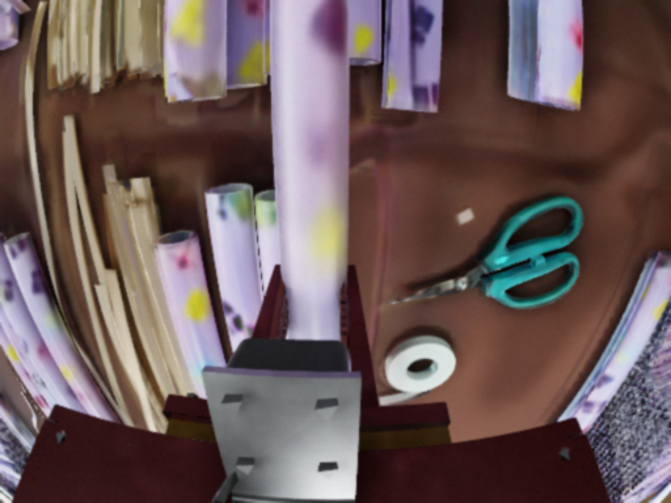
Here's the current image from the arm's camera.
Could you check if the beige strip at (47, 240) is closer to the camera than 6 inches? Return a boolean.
false
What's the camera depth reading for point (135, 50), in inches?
It's roughly 5.7 inches from the lens.
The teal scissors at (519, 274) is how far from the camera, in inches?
8.1 inches, roughly.
